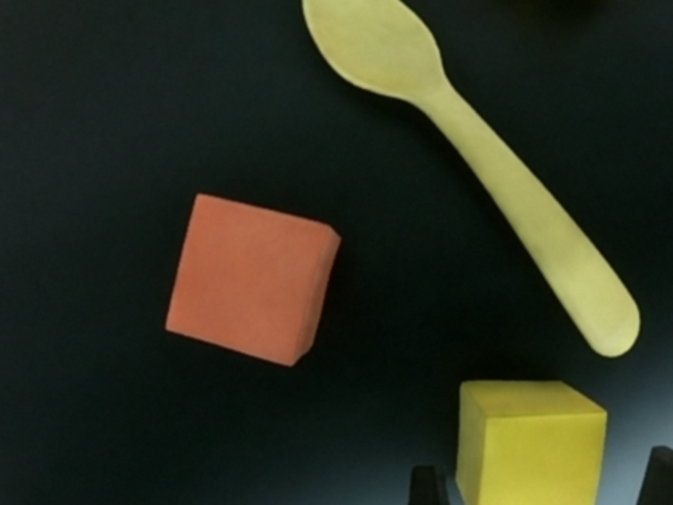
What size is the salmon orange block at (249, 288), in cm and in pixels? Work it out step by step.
True size ≈ 3.5 cm
Opposite edges: (233, 349), (270, 210)
Apparent size = √((270 − 233)² + (349 − 210)²) = 144 px
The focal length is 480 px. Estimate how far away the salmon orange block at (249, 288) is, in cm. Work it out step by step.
Depth = focal length × true size / apparent size = 480 × 3.5 / 144 = 11.7 cm
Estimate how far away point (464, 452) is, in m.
0.14
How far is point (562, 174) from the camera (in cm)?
14.6
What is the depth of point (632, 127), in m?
0.14
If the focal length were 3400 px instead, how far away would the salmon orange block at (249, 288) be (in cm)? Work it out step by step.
Depth = focal length × true size / apparent size = 3400 × 3.5 / 144 = 82.6 cm
